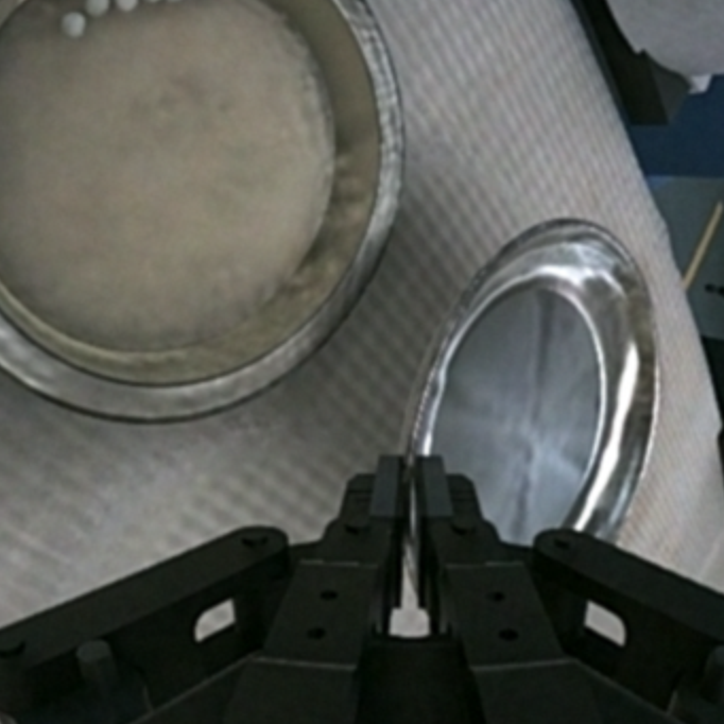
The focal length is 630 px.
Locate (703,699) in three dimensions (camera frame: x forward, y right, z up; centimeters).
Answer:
(7.0, 4.7, -4.7)

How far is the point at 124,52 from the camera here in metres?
0.139

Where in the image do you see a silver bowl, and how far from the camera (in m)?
[124, 179], 0.147 m

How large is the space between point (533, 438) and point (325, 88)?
13.0 cm

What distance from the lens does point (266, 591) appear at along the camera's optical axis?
4.11 inches

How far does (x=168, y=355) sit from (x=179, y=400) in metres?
0.018

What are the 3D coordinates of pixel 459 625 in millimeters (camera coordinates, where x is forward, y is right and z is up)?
(75, 12, -34)

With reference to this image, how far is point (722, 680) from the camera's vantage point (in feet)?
0.223

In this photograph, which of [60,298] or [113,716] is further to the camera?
[60,298]

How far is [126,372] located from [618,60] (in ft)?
0.986

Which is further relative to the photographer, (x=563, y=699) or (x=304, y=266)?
(x=304, y=266)

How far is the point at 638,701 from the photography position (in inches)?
2.57

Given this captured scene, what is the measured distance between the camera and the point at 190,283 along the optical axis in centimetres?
16.5

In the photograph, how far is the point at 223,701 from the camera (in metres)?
0.069

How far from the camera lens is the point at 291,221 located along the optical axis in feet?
0.593

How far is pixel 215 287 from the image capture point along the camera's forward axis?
17.0 cm

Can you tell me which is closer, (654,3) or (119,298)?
(119,298)

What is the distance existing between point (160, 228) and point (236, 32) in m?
0.059
